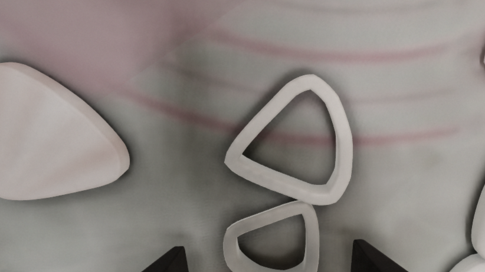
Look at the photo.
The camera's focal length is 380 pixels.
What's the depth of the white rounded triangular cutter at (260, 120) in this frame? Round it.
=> 0.10 metres.
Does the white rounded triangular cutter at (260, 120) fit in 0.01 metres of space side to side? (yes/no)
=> No.
